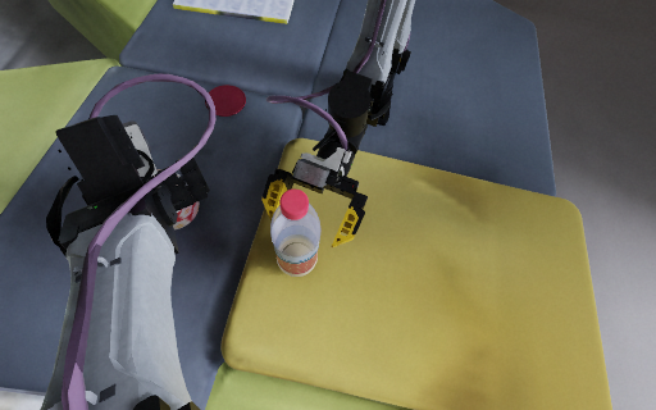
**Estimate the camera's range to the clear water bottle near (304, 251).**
About 416 millimeters.

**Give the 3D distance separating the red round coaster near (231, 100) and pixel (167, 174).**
About 495 millimeters.

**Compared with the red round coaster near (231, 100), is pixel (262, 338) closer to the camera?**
Yes.

